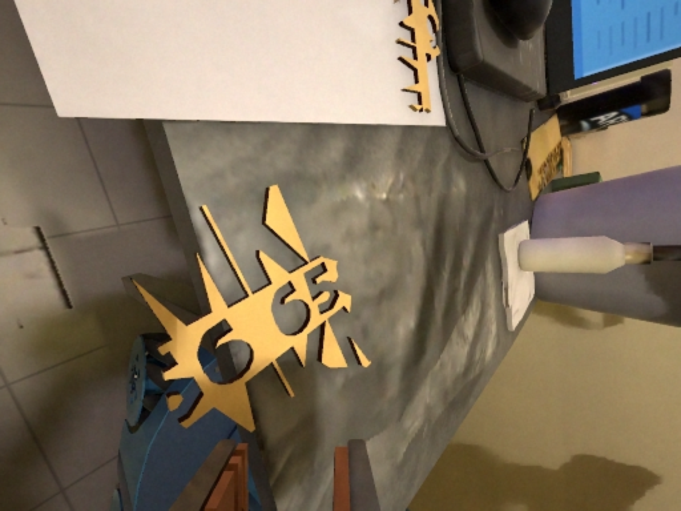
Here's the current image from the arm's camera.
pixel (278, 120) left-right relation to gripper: Left
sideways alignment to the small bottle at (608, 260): 257 mm right
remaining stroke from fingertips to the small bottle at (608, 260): 190 mm
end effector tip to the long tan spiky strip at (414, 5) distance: 225 mm
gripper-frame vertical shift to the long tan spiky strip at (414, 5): 194 mm up
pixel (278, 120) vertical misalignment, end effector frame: 100 mm up
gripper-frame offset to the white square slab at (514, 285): 196 mm right, 15 mm up, 231 mm forward
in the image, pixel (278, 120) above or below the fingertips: Above
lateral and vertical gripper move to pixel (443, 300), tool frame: 85 mm right, 17 mm up
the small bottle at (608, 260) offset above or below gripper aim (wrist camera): 43 mm up
